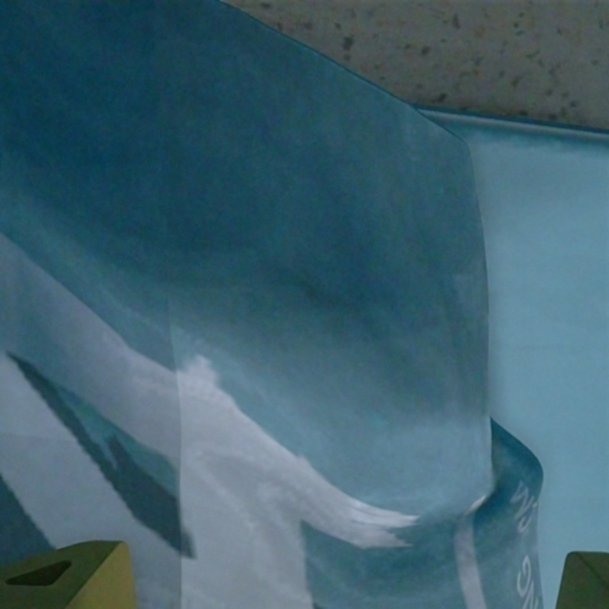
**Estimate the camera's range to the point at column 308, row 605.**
about 10.7cm

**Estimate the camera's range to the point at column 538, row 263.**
about 13.9cm

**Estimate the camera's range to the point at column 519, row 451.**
about 11.7cm

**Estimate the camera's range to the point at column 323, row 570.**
about 10.8cm

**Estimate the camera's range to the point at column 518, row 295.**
about 13.9cm

